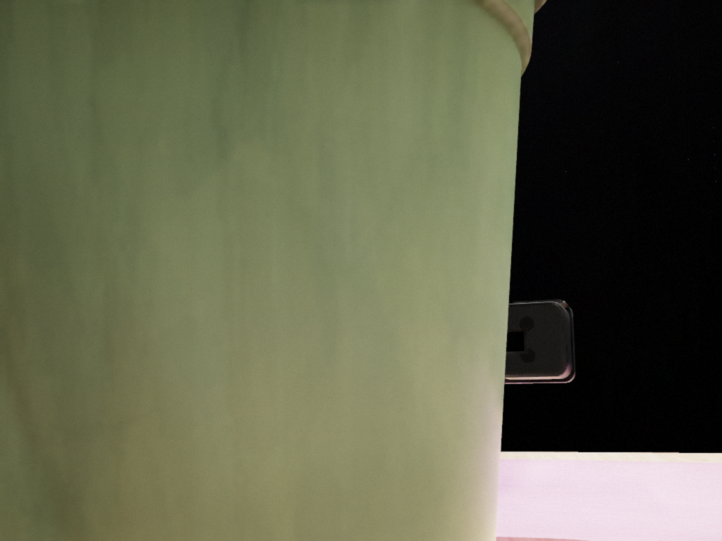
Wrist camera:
depth reading for the spot at (x=633, y=5)	1.61 m
the spot at (x=667, y=367) distance to camera	1.53 m
the spot at (x=222, y=447) observed depth	0.15 m
range to the spot at (x=432, y=78)	0.18 m
viewer distance to the spot at (x=588, y=111)	1.59 m
measured distance the spot at (x=594, y=270) to the spot at (x=588, y=111)	0.31 m
the spot at (x=563, y=5) range from camera	1.63 m
camera range to the spot at (x=594, y=270)	1.56 m
